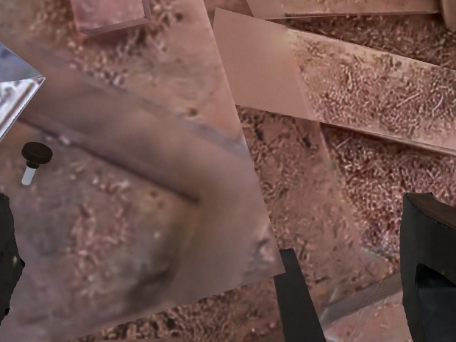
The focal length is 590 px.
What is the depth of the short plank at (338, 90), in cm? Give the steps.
Physical size: about 15.2 cm
Edge pixels: (330, 124), (352, 42)
Apparent size = sqrt((352 - 330)^2 + (124 - 42)^2) = 85 px
Depth = focal length * physical size / apparent size = 590 * 15.2 / 85 = 105.5 cm
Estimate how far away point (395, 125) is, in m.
1.062
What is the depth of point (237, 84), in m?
1.056
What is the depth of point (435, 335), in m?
0.091
